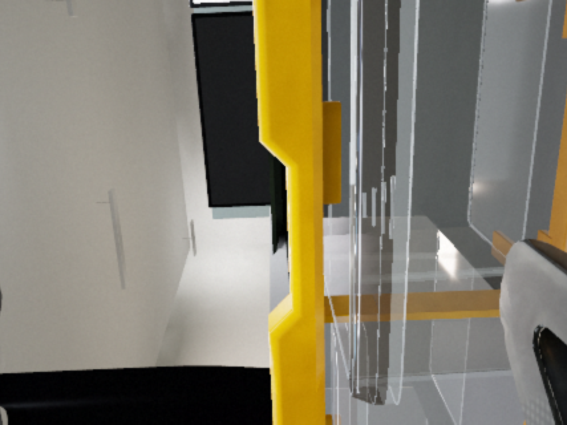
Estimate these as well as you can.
Q1. Given the spot at pixel (223, 377) and the spot at pixel (279, 376), return the one farther from the camera.
A1. The spot at pixel (223, 377)

Q2. What's the range from the camera to the spot at pixel (238, 420)? A rough figure will do.
A2. About 1.5 metres

Q3. Using depth, how far is the spot at pixel (235, 416) from the spot at pixel (279, 376)? A rough figure will do.
A3. About 1.4 metres

Q4. If I'm looking through this camera, how far away is the spot at pixel (185, 384)? A rough figure will do.
A4. About 1.4 metres

Q5. Can you tell if the spot at pixel (140, 424) is closer to the camera than the spot at pixel (513, 312)?
A5. Nope

Q6. Depth estimate for the spot at pixel (235, 416), please. A rough figure will do.
A6. About 1.5 metres

Q7. Please compute the straight-line distance between the spot at pixel (223, 377) and the spot at pixel (513, 312). A rough figure will do.
A7. About 1.4 metres

